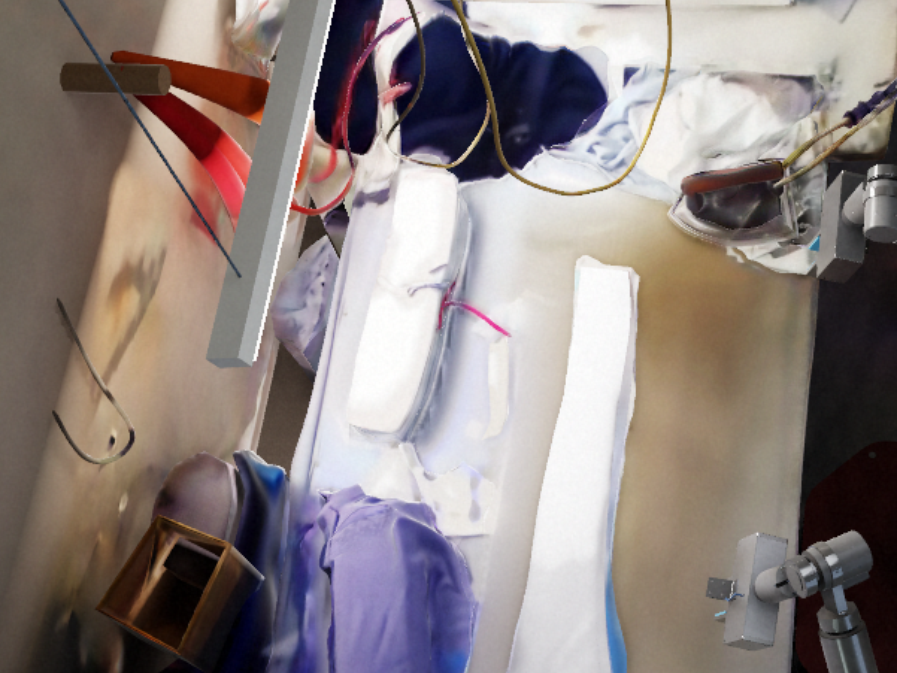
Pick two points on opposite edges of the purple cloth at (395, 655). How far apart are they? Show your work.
Actual size ≈ 21.7 cm
Edge pixels: (328, 659), (470, 651)
Apparent size = √((470 − 328)² + (659 − 651)²) = 142 px
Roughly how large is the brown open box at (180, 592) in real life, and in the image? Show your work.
Actual size ≈ 17.9 cm
Edge pixels: (151, 645), (212, 535)
Apparent size = √((212 − 151)² + (645 − 535)²) = 126 px
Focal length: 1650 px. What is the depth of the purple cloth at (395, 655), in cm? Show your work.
Depth = focal length × actual size / apparent size = 1650 × 21.7 / 142 = 252.1 cm
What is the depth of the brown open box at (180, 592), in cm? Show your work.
Depth = focal length × actual size / apparent size = 1650 × 17.9 / 126 = 234.4 cm
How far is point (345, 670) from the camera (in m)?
2.344
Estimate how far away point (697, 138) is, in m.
2.699
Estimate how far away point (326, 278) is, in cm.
283.8
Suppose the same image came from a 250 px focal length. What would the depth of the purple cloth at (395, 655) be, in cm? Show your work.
Depth = focal length × actual size / apparent size = 250 × 21.7 / 142 = 38.2 cm
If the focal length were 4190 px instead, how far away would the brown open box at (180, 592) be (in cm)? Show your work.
Depth = focal length × actual size / apparent size = 4190 × 17.9 / 126 = 595.2 cm
